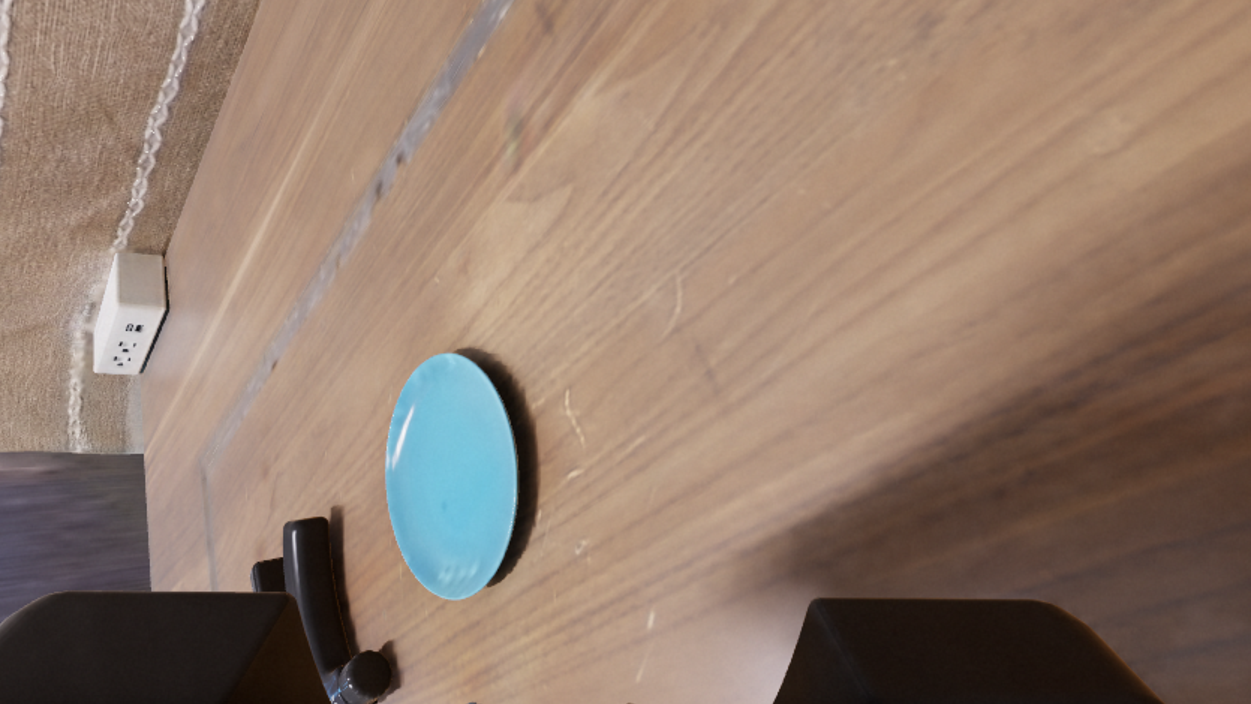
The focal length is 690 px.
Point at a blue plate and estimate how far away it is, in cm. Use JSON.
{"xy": [436, 465], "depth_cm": 29.8}
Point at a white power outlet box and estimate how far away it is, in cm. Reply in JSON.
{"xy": [126, 352], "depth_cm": 74.3}
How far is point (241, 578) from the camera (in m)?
0.492
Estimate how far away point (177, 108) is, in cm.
58.2
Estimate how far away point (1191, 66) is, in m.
0.122
